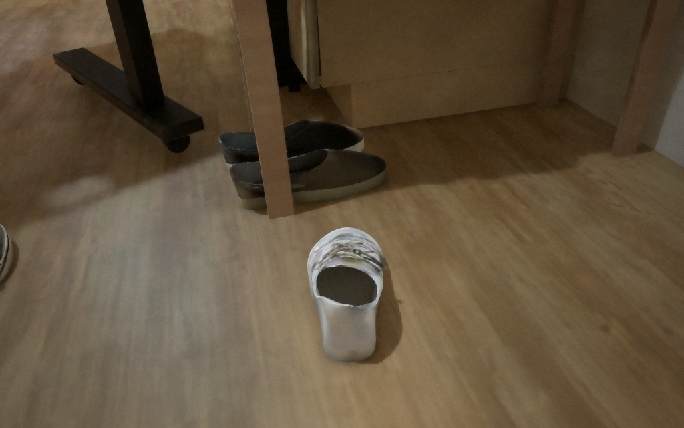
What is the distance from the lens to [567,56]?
1165 mm

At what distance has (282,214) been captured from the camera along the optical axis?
856mm

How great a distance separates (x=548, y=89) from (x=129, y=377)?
3.289 feet

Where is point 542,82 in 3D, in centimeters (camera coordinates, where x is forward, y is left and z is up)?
(116.0, -43.9, 28.7)

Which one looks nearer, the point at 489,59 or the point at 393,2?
the point at 393,2

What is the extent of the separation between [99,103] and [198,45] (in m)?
0.497

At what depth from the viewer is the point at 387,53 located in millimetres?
1057

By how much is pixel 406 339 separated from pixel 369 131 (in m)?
0.584

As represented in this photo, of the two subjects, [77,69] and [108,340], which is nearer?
[108,340]

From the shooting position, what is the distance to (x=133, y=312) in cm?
68.7

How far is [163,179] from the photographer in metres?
0.980

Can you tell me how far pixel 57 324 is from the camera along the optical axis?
0.676m

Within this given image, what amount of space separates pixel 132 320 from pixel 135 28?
58.9cm

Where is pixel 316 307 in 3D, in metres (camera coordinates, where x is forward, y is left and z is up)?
(0.671, 0.032, -0.118)

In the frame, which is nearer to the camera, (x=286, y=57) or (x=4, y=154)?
(x=4, y=154)

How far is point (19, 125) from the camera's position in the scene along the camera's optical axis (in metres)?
1.220

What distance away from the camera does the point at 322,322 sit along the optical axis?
639mm

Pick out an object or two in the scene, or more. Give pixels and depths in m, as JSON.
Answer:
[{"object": "white sneaker", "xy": [334, 280], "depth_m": 0.689}, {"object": "dark shoe", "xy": [334, 168], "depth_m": 0.874}]
